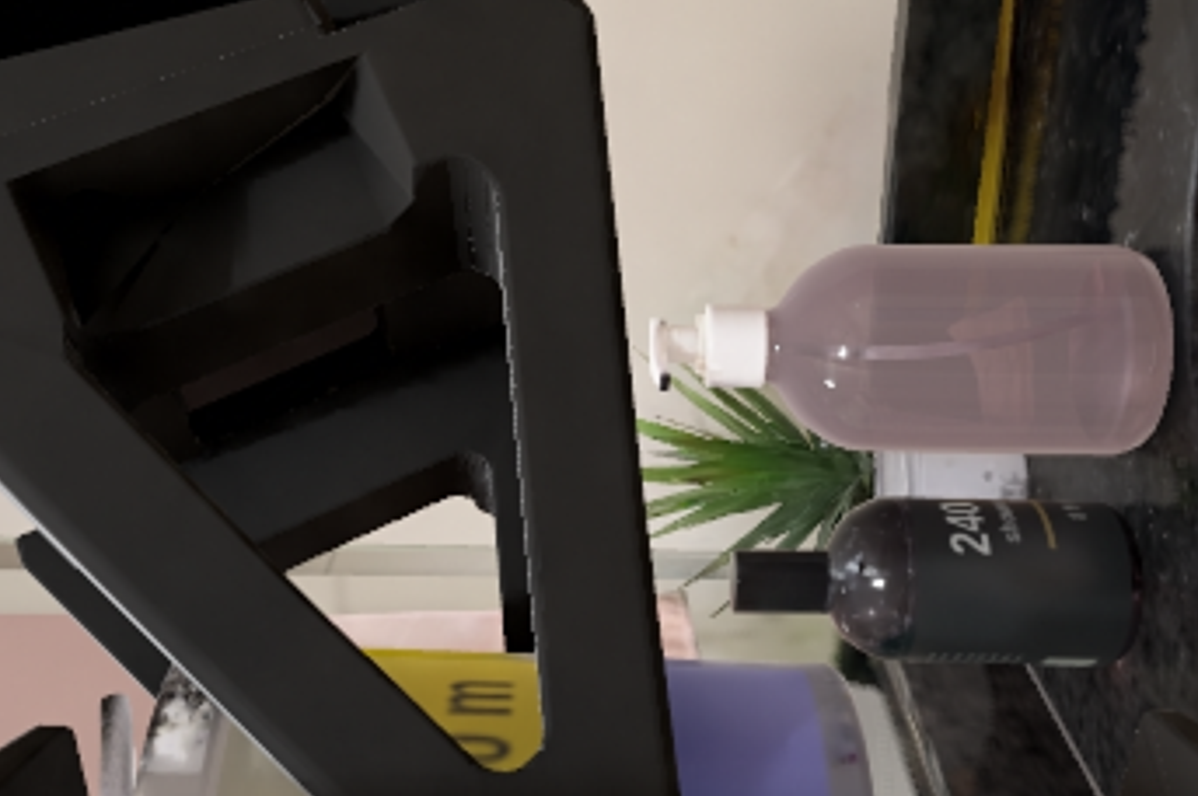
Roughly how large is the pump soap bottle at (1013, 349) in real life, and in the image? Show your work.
Physical size ~ 13.2 cm
Endpoints: (769, 349), (1173, 349)
Size in pixels = 1173 - 769 = 404 px
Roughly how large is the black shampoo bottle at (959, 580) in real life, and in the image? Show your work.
Physical size ~ 10.6 cm
Endpoints: (834, 577), (1145, 585)
Size in pixels = sqrt((1145 - 834)**2 + (585 - 577)**2) = 311 px
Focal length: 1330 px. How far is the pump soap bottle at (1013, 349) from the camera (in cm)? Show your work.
Distance from the camera = focal length * physical size / size in pixels = 1330 * 13.2 / 404 = 43.5 cm
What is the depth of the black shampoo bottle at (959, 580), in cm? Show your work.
Distance from the camera = focal length * physical size / size in pixels = 1330 * 10.6 / 311 = 45.3 cm
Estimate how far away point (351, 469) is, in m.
0.154
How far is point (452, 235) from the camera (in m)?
0.119
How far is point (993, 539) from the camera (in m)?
0.462
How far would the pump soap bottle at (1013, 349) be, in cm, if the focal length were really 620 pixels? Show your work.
Distance from the camera = focal length * physical size / size in pixels = 620 * 13.2 / 404 = 20.3 cm
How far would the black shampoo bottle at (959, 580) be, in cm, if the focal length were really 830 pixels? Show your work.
Distance from the camera = focal length * physical size / size in pixels = 830 * 10.6 / 311 = 28.3 cm
